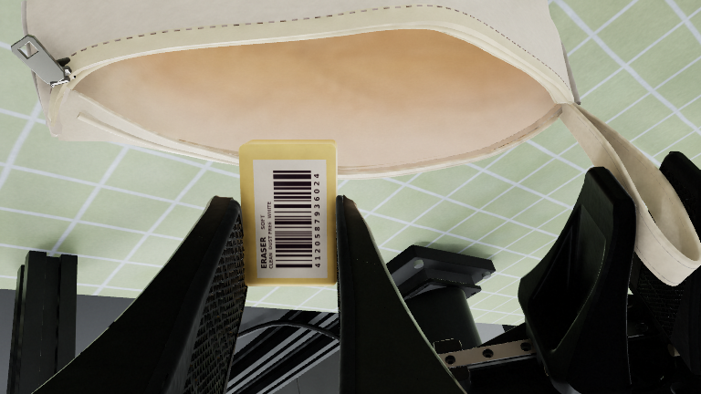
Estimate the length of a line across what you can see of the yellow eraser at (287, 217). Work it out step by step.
True size ≈ 3.3 cm
Edge pixels: (287, 139), (287, 286)
Size in pixels = 286 − 139 = 147 px
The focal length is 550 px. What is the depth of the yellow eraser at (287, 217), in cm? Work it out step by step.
Depth = focal length × true size ÷ size in pixels = 550 × 3.3 ÷ 147 = 12.3 cm
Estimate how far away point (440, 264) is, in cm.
51.7
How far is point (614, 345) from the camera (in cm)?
18.4
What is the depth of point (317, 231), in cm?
12.3
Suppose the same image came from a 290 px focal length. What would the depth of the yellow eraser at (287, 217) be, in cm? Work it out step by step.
Depth = focal length × true size ÷ size in pixels = 290 × 3.3 ÷ 147 = 6.5 cm
